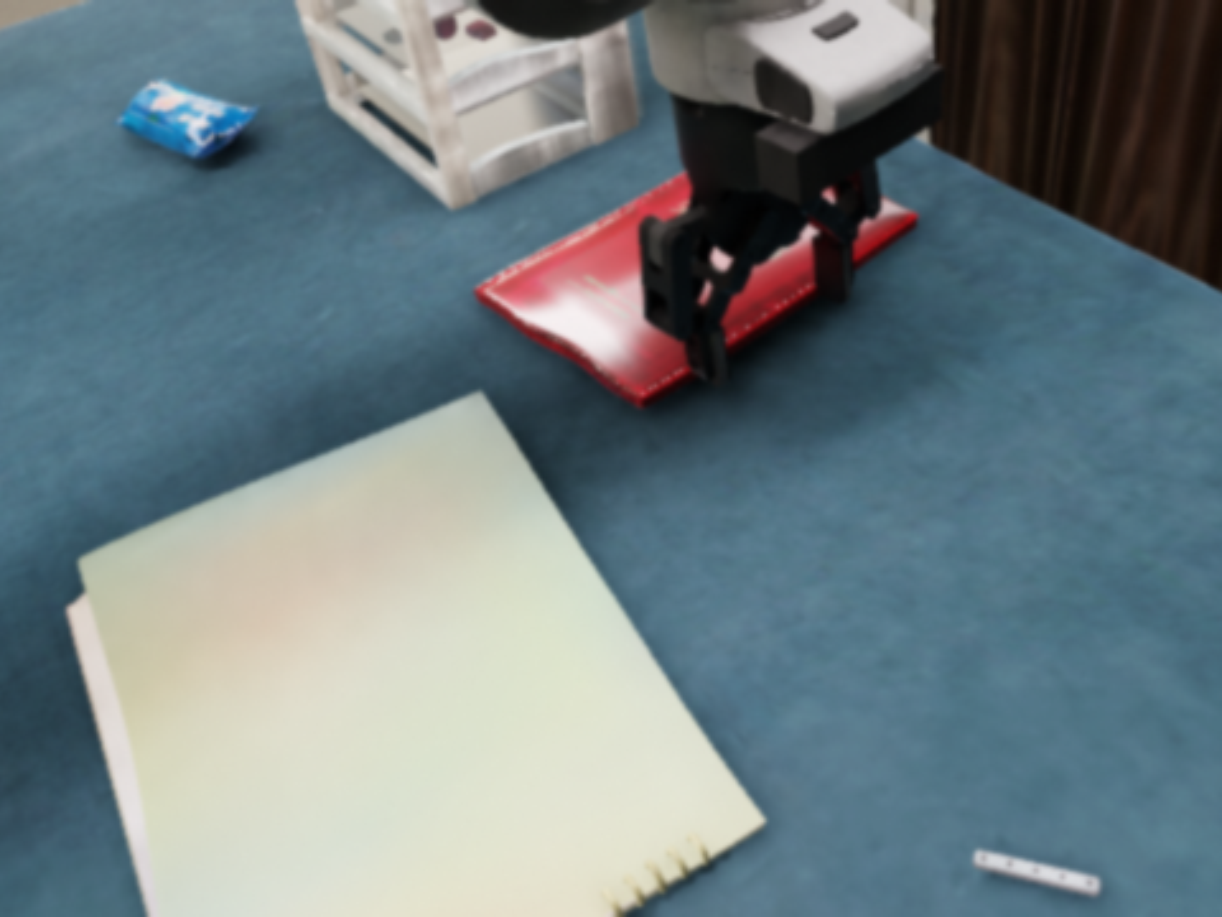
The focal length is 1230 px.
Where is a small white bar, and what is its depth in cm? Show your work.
Location: (1006, 869)
Edge pixels: (975, 857), (1099, 887)
Size in pixels = √((1099 - 975)² + (887 - 857)²) = 128 px
Actual size ≈ 4.3 cm
Distance from the camera = focal length · actual size / size in pixels = 1230 · 4.3 / 128 = 41.3 cm
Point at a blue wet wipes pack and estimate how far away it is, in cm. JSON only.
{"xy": [194, 113], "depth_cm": 90.2}
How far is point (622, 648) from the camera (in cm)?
53.1
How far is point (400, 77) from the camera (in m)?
0.82
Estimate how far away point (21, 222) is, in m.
0.88
